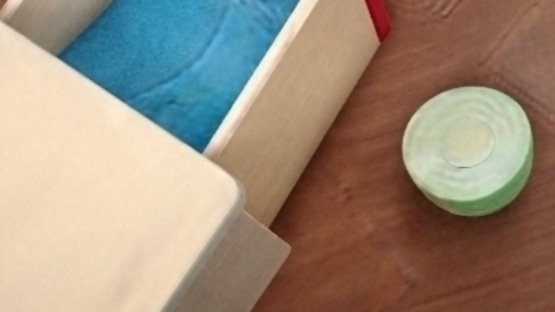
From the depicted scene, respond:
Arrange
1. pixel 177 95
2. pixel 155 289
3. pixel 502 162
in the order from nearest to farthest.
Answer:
pixel 155 289 < pixel 502 162 < pixel 177 95

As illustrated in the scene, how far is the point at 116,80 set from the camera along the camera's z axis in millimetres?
365

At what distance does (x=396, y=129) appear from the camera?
382 mm

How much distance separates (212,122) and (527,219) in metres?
0.135

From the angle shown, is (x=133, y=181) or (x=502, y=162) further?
(x=502, y=162)

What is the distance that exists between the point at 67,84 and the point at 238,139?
0.062 metres

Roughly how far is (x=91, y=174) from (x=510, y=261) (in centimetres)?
17.1

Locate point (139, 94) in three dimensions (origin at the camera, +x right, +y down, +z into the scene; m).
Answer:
(-0.056, -0.025, 0.360)

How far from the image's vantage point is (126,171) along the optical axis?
0.294m

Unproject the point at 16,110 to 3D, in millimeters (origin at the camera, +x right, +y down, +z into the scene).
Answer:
(-91, -16, 311)

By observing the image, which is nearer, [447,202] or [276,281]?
[447,202]

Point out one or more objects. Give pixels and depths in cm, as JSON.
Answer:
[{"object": "green toy half cabbage", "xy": [468, 172], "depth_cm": 33.3}]

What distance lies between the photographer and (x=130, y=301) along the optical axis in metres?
0.281

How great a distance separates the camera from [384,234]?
1.216 ft

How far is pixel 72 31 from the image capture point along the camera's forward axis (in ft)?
1.240

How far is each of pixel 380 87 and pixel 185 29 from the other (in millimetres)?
90

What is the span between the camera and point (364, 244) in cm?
37.1

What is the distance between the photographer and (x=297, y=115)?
349mm
